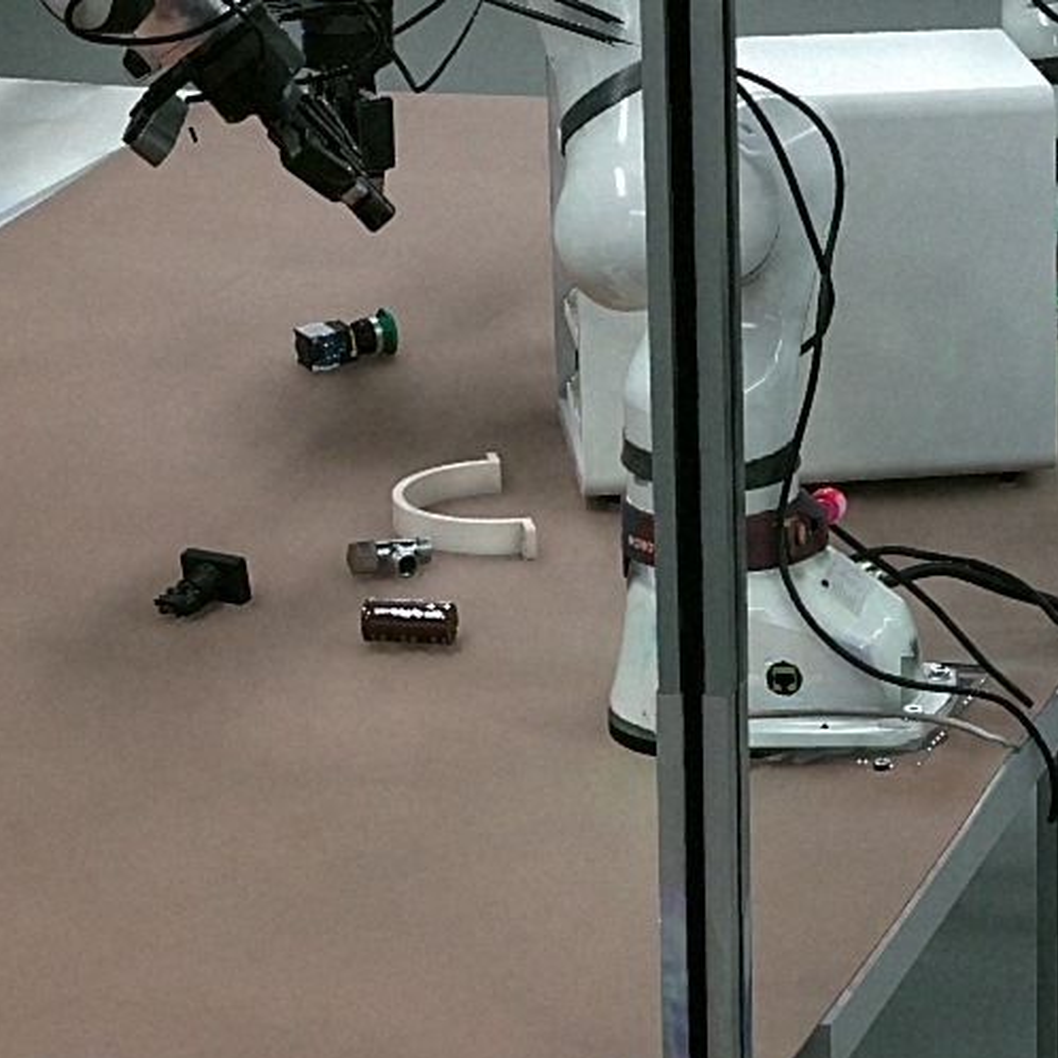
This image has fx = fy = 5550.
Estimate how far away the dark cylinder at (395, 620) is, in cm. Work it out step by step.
Physical size ≈ 6.7 cm
Edges: (361, 619), (458, 624)
Size in the image = √((458 − 361)² + (624 − 619)²) = 97 px
Distance = focal length × physical size ÷ size in the image = 5550 × 6.7 ÷ 97 = 383.4 cm
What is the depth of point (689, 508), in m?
2.860
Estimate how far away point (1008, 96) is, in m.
3.990
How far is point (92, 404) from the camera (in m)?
4.407
